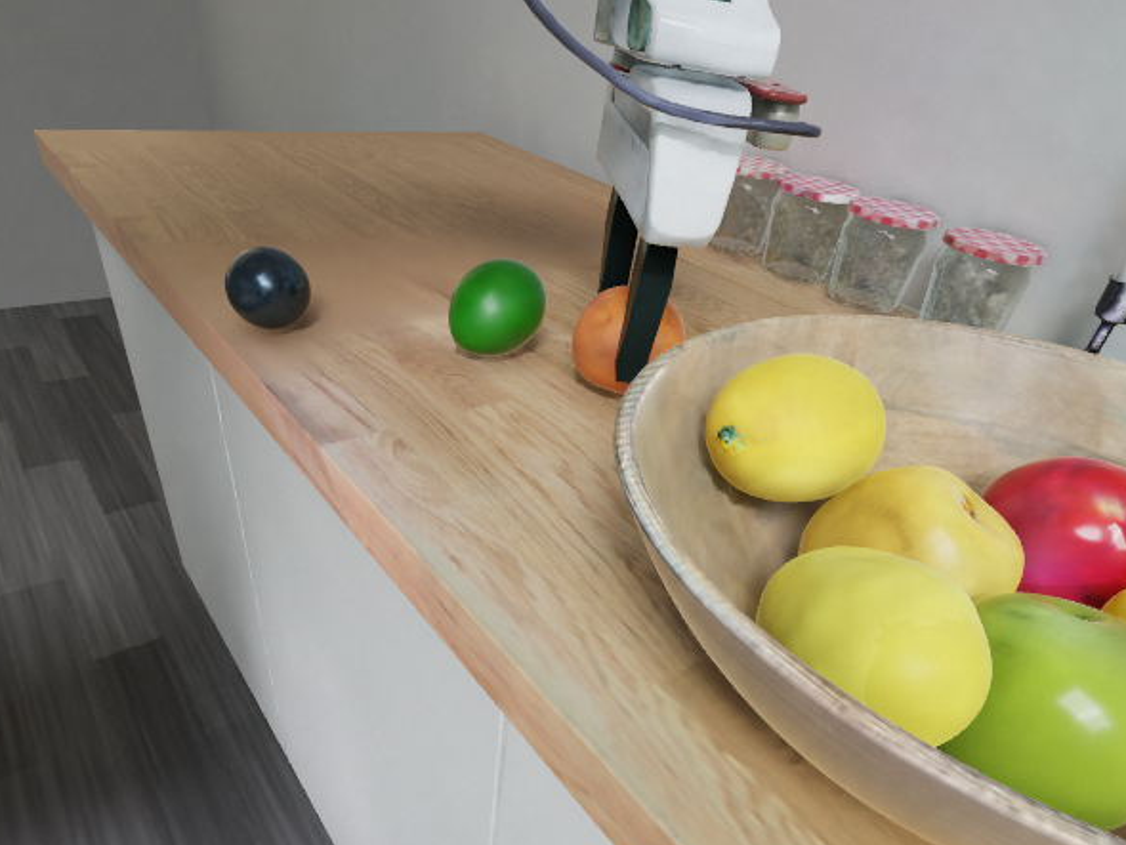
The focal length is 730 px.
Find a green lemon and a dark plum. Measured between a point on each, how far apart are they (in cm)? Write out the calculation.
Green lemon: at (497, 309), depth ≈ 51.6 cm
Dark plum: at (273, 273), depth ≈ 51.1 cm
Difference across the image ≈ 15.6 cm
Depth difference = 51.6 − 51.1 = 0.5 cm
Distance = √(difference across the image² + depth difference²) = √(15.6² + 0.5²) = 15.6 cm
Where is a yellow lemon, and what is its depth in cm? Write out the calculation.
Position in the image: (768, 426)
Edge pixels: (706, 427), (885, 427)
Size in pixels = 885 − 706 = 179 px
Physical size ≈ 7.5 cm
Depth = focal length × physical size ÷ size in pixels = 730 × 7.5 ÷ 179 = 30.6 cm
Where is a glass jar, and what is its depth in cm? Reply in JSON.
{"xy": [796, 243], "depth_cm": 78.3}
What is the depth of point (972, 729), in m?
0.228
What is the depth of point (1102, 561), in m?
0.286
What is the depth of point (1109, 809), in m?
0.216
